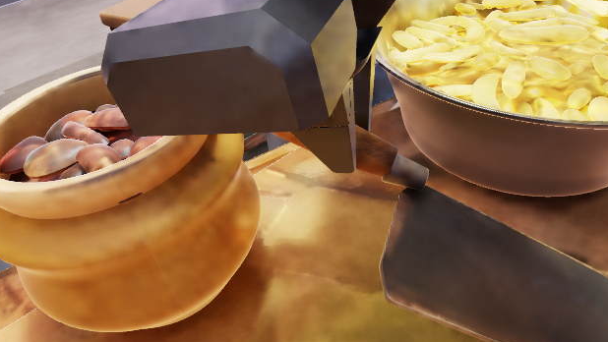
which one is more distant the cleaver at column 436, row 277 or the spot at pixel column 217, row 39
The cleaver at column 436, row 277.
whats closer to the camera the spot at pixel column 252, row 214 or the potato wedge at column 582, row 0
The spot at pixel column 252, row 214.
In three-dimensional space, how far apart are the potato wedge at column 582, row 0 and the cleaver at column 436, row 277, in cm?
28.5 cm.
